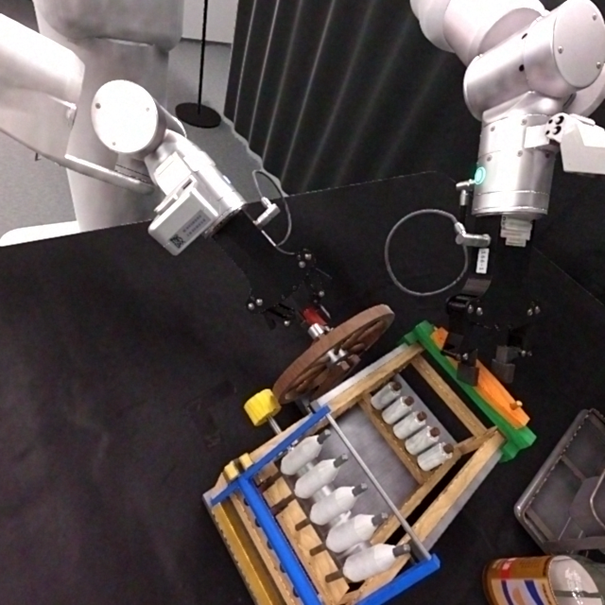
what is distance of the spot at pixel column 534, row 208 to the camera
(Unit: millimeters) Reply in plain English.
About 274 mm from the camera.
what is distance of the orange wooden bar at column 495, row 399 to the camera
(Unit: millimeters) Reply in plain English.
About 308 mm from the camera.
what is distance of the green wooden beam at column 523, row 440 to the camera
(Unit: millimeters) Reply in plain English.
About 303 mm from the camera.
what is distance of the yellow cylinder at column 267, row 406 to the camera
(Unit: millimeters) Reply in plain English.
About 304 mm from the camera.
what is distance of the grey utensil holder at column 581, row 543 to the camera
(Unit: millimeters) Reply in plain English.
About 317 mm from the camera.
